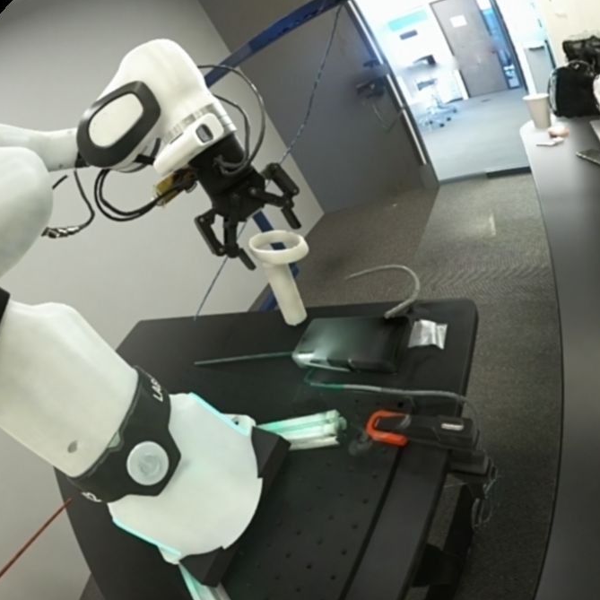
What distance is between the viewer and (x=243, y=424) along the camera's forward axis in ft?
1.064

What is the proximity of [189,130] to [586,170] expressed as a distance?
2.395 feet

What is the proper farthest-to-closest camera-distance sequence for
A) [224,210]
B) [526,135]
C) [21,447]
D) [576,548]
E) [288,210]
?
[21,447] > [526,135] > [288,210] > [224,210] > [576,548]

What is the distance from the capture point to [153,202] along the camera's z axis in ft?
1.186

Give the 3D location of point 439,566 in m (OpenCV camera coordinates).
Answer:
(0.260, 0.549, 0.446)

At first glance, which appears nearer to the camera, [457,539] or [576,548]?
[576,548]

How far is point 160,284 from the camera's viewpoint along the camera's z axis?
1996 millimetres

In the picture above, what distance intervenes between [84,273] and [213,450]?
1853 millimetres

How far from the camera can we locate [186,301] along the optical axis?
6.998ft

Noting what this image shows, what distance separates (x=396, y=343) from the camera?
0.338 m

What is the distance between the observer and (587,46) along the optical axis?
0.485 meters

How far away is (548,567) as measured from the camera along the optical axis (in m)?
0.125

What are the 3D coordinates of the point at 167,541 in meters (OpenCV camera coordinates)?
(-0.131, 0.211, 0.215)

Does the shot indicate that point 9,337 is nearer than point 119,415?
Yes

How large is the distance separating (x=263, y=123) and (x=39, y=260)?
1.799m

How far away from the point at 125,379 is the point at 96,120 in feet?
0.948

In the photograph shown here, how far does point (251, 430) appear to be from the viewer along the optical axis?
317mm

